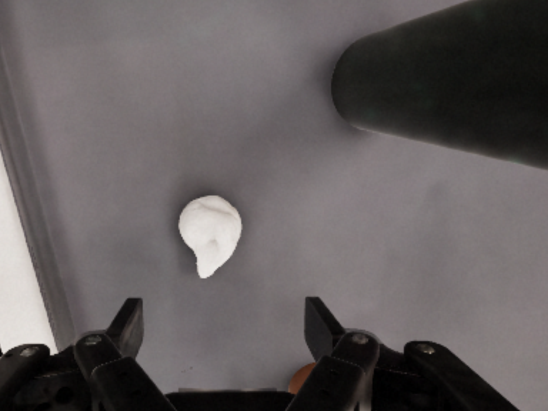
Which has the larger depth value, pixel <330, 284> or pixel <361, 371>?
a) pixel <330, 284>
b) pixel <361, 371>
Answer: a)
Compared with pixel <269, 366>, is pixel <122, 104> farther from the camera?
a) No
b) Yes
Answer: a)
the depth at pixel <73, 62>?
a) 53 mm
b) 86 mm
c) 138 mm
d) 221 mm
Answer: d)
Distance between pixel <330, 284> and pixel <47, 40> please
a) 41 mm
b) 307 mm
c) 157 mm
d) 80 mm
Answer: b)
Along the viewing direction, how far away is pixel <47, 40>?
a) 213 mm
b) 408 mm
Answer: a)
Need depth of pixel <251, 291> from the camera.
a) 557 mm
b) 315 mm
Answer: b)
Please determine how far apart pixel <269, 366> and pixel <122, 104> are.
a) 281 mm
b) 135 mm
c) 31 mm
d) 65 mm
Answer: a)
